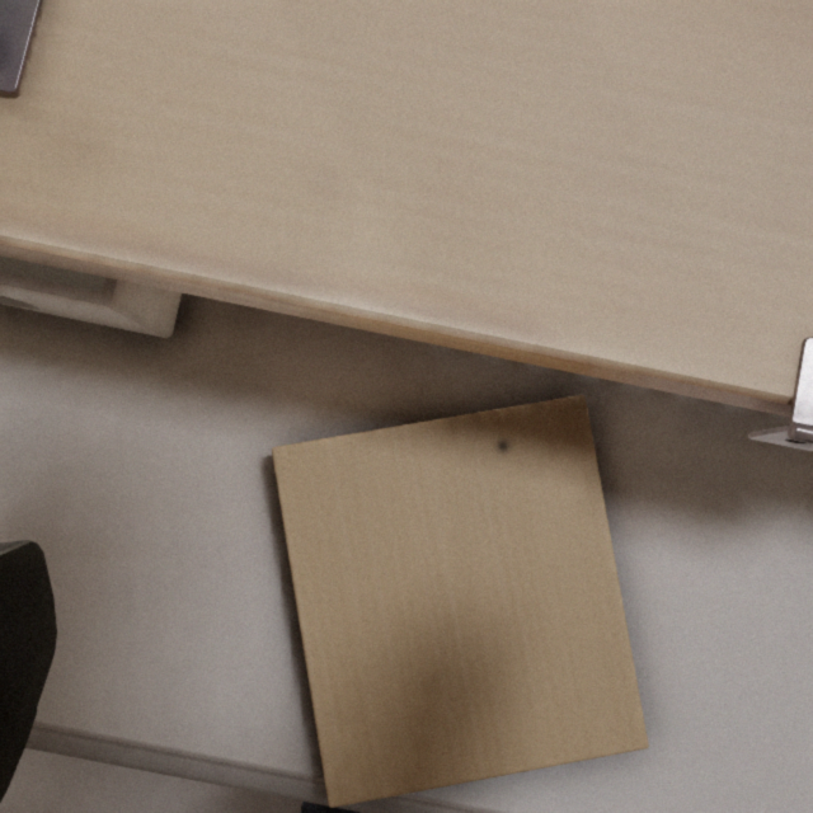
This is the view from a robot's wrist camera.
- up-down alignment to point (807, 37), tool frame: 6 centimeters up
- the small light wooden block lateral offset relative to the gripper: 1 centimeter to the right
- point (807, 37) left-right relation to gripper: right
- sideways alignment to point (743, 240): 5 centimeters to the right
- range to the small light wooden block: 19 centimeters
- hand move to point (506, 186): 1 centimeter to the right, 3 centimeters up and 6 centimeters forward
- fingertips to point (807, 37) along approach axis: 8 centimeters
